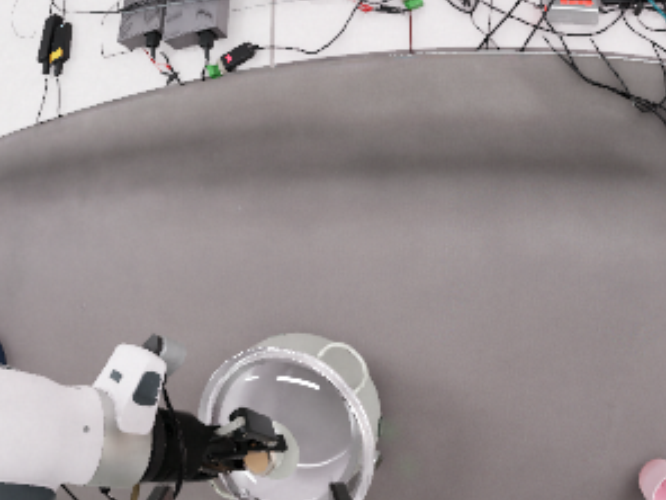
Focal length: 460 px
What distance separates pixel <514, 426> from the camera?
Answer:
Roughly 61.4 cm.
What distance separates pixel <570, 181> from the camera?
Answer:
Roughly 62.5 cm.
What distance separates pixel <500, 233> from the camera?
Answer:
Roughly 64.7 cm.
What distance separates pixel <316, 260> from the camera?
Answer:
Roughly 71.5 cm.
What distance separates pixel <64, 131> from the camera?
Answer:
Roughly 89.4 cm.
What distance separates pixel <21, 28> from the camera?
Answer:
Roughly 101.6 cm.
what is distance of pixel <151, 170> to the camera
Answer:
Its depth is about 81.4 cm.
